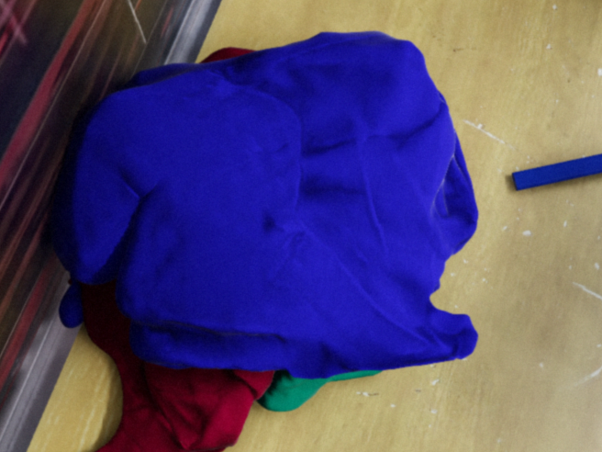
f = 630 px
camera range to the blue cloth at (178,198) (cm): 45.7
depth at the point at (321,429) (cm): 54.0
camera-to-point at (319,399) distance (cm): 54.6
3D dist the blue cloth at (178,198) to the point at (191,163) (cm): 2.8
distance the point at (235,7) to the point at (378,96) (cm): 24.3
point-to-point distance the point at (321,429)–the point at (319,399) (cm): 2.5
distance from the point at (209,71) to the point at (332,137) (cm): 10.8
depth order the point at (209,71) vs the point at (235,7) - farther: point at (235,7)
